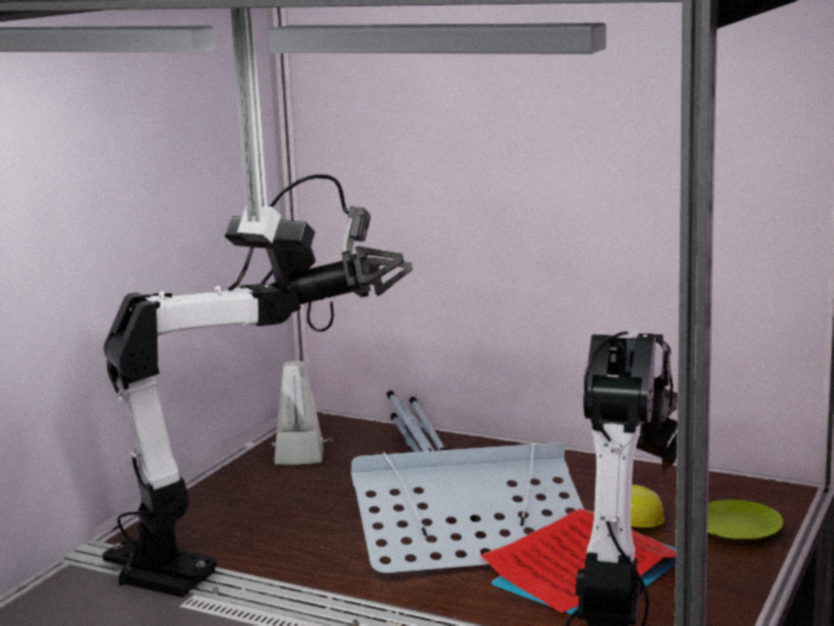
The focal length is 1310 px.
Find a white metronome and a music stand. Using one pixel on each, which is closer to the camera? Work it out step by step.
White metronome: pixel (291, 446), depth ≈ 265.7 cm
Music stand: pixel (456, 489), depth ≈ 235.1 cm
Comparison: 235.1 < 265.7
Answer: music stand
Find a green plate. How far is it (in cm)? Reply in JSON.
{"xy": [769, 522], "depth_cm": 230.9}
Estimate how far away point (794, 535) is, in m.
2.27
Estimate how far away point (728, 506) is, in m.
2.37
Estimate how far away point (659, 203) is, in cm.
246.0
